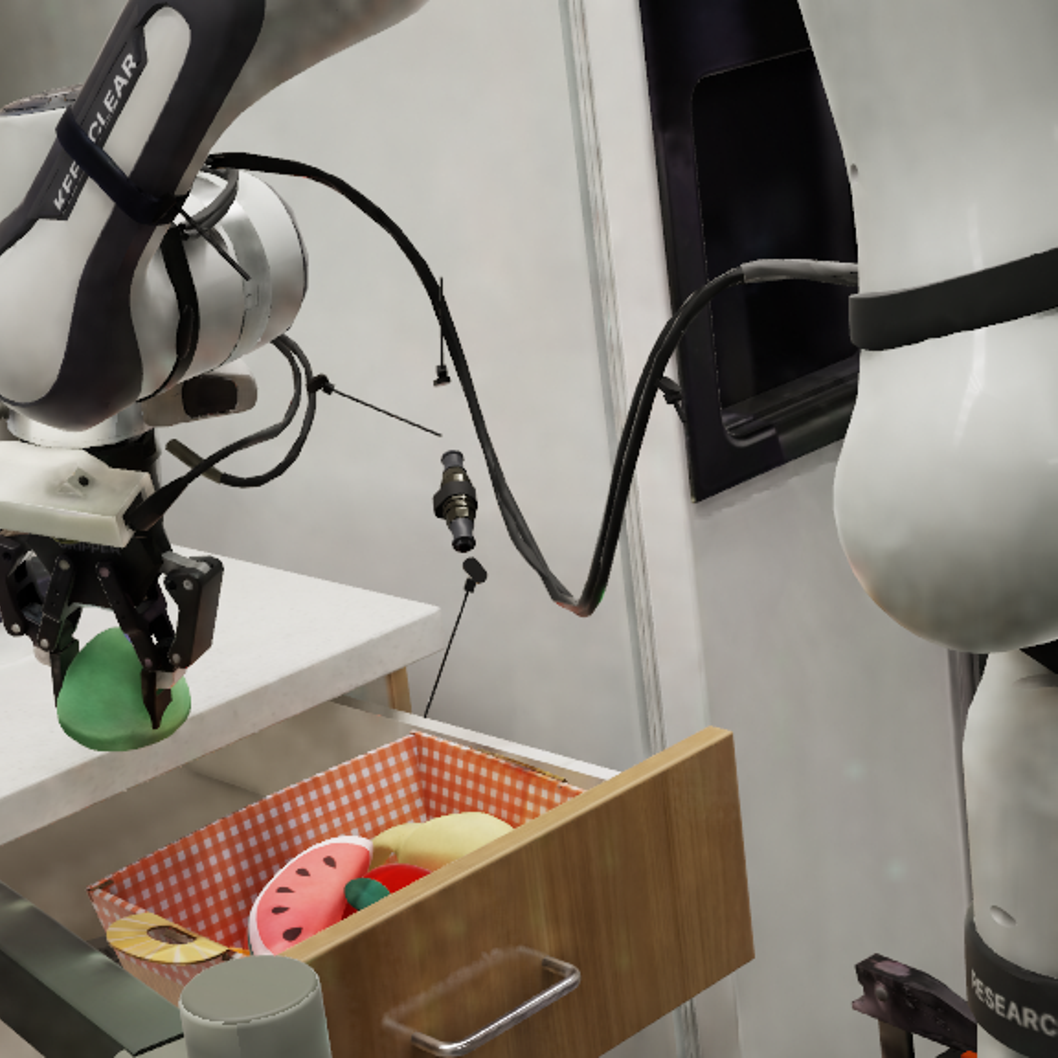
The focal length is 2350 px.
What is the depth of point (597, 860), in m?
1.330
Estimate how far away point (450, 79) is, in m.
1.526
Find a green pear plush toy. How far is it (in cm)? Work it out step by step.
Pixel: (103, 669)
Endpoints: (71, 665), (166, 738)
Apparent size = √((166 − 71)² + (738 − 665)²) = 120 px
Actual size ≈ 6.7 cm
Depth = focal length × actual size / apparent size = 2350 × 6.7 / 120 = 131.2 cm
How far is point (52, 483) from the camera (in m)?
1.171
